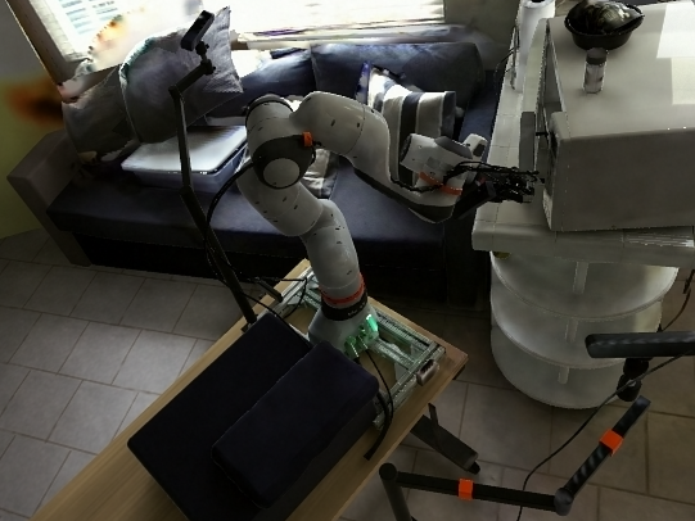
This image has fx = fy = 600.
If you measured straight from the spot at pixel [252, 143] to the dark rectangular block at [310, 412] with a ruler, what would you get? Measure in cm. Reply in plain English.
roughly 61 cm
What's the distance to the dark rectangular block at [310, 412] from the camera position? Measure in cm. Reply in plain English.
Estimated at 134 cm.
What is the depth value of the black snack bag at [617, 21]? Measure in cm. Reply in plain English.
Looks like 144 cm.
how far away is the large white box at [667, 113] from the camera in this shot
Measure in cm. Reply in plain English.
I'd estimate 131 cm.
